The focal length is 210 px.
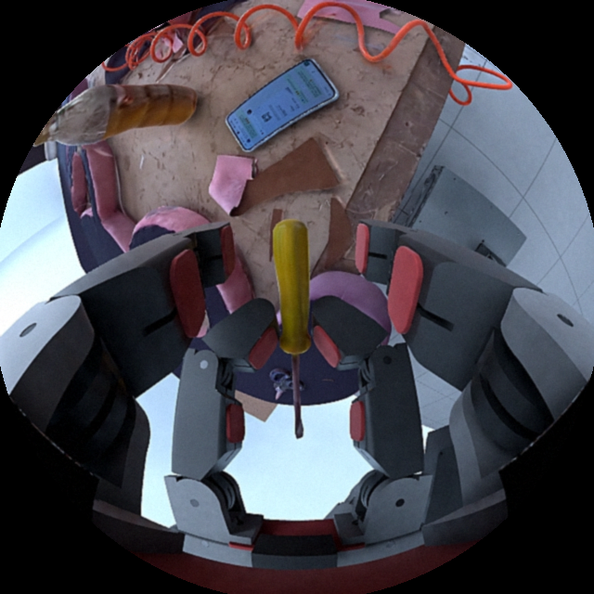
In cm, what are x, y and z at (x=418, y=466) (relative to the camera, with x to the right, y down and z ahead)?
(7.2, 10.0, 8.1)

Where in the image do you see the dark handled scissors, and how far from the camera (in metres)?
(287, 379), 0.451 metres

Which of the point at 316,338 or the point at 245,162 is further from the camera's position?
the point at 245,162

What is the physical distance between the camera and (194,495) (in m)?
0.074

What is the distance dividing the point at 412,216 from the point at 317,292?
0.828 meters

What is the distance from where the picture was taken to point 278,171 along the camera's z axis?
26.7 centimetres

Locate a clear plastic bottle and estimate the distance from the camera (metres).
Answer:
(166,111), 0.182 metres

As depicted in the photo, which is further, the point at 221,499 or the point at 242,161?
the point at 242,161

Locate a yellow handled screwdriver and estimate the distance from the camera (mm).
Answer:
(284, 251), 136 mm

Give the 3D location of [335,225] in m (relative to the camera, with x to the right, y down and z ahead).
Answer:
(0.058, -0.106, 0.298)

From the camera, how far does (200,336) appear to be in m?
0.520

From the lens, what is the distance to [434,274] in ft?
0.186

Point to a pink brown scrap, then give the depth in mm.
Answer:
[238,194], 311 mm

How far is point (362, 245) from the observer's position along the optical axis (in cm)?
13.7

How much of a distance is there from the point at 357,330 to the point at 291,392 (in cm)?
43.2

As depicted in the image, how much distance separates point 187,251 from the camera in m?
0.076

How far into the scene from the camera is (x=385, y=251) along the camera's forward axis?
12.3cm

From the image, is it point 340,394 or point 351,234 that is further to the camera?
point 340,394

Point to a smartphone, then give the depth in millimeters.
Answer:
(297, 91), 182 millimeters

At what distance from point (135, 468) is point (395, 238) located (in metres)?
0.144

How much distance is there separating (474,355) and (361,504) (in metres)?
0.134

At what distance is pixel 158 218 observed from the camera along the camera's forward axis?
0.319 meters
